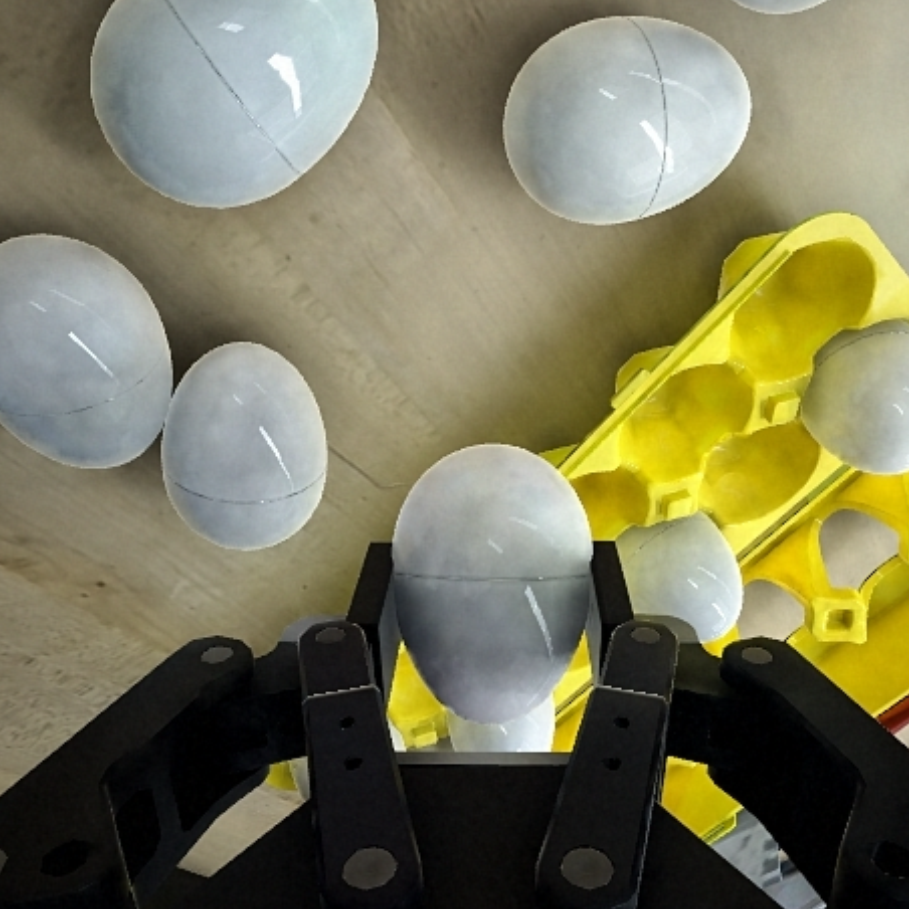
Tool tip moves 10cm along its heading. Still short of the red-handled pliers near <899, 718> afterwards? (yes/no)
Yes
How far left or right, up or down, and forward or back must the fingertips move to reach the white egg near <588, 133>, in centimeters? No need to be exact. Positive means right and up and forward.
(2, 10, 3)
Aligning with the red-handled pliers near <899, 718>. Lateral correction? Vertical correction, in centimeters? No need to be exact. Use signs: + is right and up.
(25, -24)
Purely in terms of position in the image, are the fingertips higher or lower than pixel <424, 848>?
Higher
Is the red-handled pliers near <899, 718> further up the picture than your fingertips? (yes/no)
No
